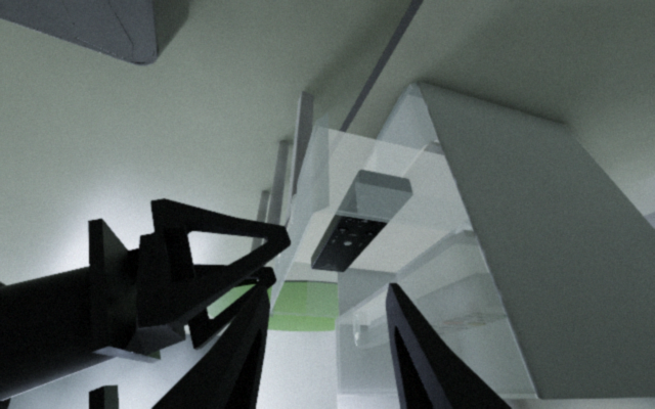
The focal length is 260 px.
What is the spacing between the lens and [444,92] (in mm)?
207

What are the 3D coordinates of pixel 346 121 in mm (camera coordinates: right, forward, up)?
(19, 253, 82)

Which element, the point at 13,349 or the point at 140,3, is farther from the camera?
the point at 140,3

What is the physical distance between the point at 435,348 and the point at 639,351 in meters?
0.115

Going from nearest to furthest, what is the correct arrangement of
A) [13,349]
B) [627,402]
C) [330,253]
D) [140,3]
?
[627,402]
[13,349]
[330,253]
[140,3]

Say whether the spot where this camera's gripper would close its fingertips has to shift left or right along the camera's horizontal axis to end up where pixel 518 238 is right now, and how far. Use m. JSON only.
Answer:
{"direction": "right", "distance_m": 0.096}

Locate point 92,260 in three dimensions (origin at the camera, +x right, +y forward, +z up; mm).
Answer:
(-114, 126, -27)

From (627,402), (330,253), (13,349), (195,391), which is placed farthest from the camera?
(330,253)

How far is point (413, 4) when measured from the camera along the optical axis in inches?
6.94

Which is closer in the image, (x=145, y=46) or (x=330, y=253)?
(x=330, y=253)

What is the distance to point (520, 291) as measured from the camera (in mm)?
111

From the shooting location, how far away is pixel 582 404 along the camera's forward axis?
9.1cm

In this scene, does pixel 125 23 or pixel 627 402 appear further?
pixel 125 23

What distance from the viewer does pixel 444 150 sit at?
15.9cm

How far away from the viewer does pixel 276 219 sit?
0.763m

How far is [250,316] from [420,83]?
0.204m

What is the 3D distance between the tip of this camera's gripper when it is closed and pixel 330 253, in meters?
0.148

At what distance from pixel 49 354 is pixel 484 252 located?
214mm

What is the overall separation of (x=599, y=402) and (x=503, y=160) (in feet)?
0.423

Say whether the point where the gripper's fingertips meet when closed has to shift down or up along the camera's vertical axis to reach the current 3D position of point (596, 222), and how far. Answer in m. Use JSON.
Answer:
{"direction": "up", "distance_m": 0.026}

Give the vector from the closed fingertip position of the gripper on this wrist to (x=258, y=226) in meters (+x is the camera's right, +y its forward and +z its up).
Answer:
(-0.045, 0.062, 0.023)

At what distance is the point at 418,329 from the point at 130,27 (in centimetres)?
64.0

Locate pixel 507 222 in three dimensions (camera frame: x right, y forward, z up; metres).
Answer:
(0.094, 0.135, -0.009)

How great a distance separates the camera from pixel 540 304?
4.33 inches

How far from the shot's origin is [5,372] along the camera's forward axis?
11.9 centimetres

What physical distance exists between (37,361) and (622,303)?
11.15 inches

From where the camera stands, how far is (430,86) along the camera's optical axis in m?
0.206
